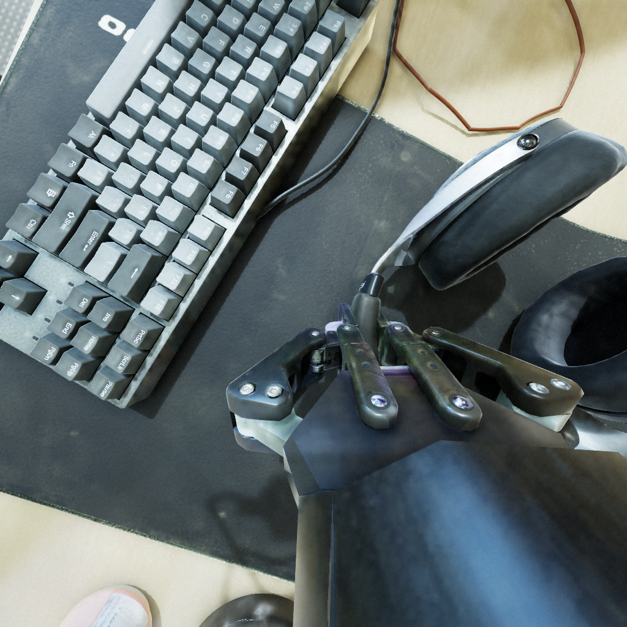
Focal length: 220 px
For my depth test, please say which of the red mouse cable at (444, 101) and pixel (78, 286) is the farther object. red mouse cable at (444, 101)
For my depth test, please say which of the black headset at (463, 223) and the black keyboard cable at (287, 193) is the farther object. black keyboard cable
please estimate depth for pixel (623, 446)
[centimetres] 14.1
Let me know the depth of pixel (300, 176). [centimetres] 19.2
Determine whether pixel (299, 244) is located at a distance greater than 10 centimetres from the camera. yes
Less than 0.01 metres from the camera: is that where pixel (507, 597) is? no
